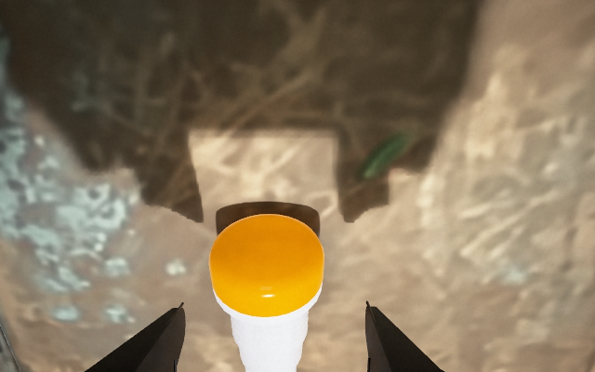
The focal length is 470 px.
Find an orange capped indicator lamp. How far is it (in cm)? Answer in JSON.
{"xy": [252, 277], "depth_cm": 10.1}
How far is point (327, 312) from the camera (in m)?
0.140
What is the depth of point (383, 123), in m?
0.109
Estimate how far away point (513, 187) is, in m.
0.118
